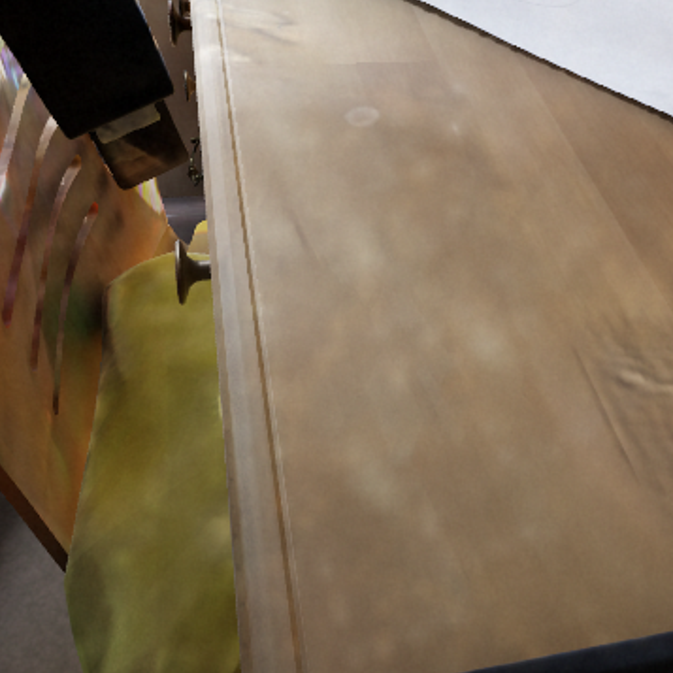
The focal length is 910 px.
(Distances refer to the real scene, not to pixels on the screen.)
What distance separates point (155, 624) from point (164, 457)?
4.21 inches

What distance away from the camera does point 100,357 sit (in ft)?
2.380

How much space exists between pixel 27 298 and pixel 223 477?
164 mm

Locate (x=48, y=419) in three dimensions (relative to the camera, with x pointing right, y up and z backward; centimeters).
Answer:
(-17.7, -4.9, -59.8)

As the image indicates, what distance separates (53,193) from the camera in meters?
0.659

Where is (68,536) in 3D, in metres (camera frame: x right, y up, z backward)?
(-0.163, -0.121, -0.603)

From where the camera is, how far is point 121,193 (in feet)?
2.524

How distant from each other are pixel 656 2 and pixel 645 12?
17 millimetres

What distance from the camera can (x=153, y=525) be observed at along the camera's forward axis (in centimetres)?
56.4

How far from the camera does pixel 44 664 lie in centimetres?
104.1

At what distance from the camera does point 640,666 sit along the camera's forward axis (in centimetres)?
17.5

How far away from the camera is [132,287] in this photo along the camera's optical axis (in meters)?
0.714

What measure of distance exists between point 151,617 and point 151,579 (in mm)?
22

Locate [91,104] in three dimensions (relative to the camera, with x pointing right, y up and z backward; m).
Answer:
(-0.053, 0.051, -0.202)

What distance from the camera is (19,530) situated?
1.152m

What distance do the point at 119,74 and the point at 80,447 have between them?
1.625 ft

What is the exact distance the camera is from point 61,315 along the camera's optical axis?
2.180 ft
